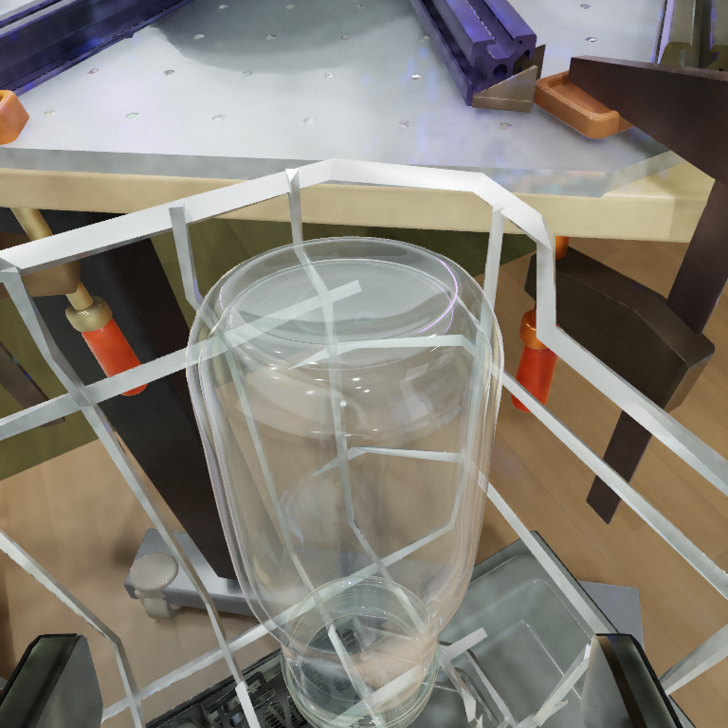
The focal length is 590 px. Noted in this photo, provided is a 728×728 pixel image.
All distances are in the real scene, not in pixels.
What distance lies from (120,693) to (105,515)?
0.892 ft

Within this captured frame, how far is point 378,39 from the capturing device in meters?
0.288

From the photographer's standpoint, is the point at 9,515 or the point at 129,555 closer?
the point at 129,555

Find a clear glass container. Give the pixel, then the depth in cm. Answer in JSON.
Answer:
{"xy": [332, 553], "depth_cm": 13.2}

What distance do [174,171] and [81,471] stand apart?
2.969 ft

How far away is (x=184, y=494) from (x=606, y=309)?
45.9cm

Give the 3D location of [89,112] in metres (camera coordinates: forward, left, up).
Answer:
(0.255, 0.118, 0.108)

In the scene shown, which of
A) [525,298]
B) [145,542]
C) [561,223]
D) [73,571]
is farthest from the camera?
[525,298]

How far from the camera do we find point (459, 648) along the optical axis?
0.778ft

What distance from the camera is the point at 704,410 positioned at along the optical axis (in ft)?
3.288

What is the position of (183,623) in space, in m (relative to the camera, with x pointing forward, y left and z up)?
(0.828, 0.252, -0.362)

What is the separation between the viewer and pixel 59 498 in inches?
38.23

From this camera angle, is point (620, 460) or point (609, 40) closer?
point (609, 40)

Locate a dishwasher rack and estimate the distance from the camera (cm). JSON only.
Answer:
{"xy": [494, 719], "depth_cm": 42.0}

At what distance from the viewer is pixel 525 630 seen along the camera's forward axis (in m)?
0.607

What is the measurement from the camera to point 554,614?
598 mm

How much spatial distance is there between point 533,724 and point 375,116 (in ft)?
0.806

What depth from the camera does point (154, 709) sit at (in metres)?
0.760

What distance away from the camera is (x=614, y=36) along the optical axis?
0.903 ft
